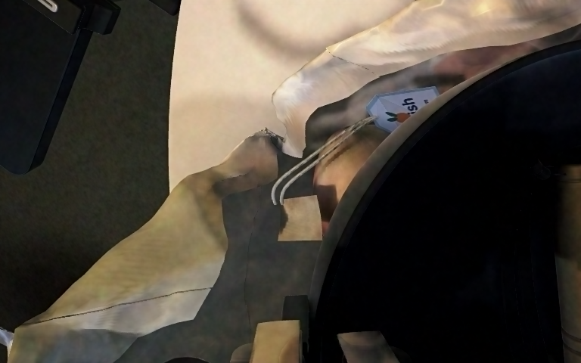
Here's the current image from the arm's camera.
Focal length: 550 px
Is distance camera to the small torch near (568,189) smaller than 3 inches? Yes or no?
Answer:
No
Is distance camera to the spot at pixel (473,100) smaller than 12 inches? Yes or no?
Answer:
Yes
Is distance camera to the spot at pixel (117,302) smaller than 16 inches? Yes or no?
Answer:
Yes
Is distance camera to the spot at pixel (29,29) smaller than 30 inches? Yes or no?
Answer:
Yes
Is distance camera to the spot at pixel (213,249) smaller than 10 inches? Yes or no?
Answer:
Yes
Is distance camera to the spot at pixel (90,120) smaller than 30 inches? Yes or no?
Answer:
No
